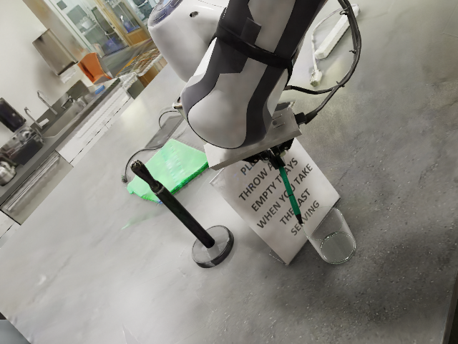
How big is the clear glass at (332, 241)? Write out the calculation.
Actual size ≈ 11.6 cm
Opposite edges: (315, 209), (344, 262)
Apparent size = √((344 − 315)² + (262 − 209)²) = 60 px
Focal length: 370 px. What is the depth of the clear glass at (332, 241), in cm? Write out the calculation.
Depth = focal length × actual size / apparent size = 370 × 11.6 / 60 = 71.5 cm
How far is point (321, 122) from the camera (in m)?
1.091
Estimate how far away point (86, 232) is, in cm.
137.6
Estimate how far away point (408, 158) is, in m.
0.830
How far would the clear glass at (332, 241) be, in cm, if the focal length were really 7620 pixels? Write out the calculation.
Depth = focal length × actual size / apparent size = 7620 × 11.6 / 60 = 1473.2 cm
